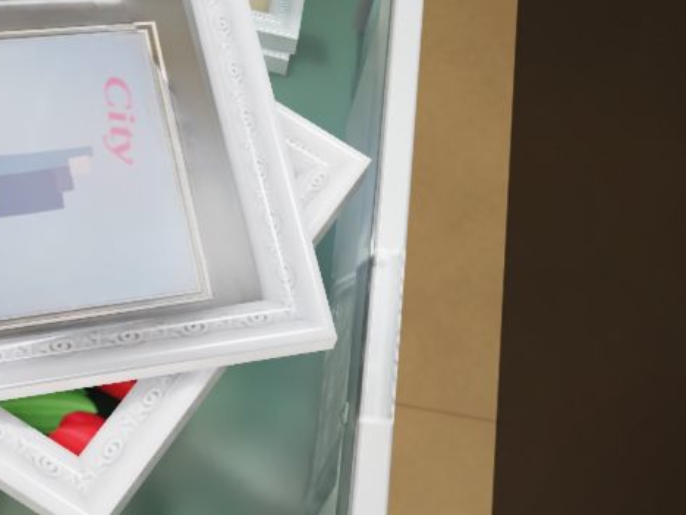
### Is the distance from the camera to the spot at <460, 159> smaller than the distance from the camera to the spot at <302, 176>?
no

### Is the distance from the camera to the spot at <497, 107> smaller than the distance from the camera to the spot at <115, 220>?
no

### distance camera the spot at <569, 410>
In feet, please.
~5.7 feet

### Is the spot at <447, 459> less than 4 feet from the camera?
no

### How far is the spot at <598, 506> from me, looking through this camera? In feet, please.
~5.5 feet

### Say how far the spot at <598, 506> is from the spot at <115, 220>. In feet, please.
~4.4 feet

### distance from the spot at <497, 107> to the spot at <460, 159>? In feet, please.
~0.5 feet

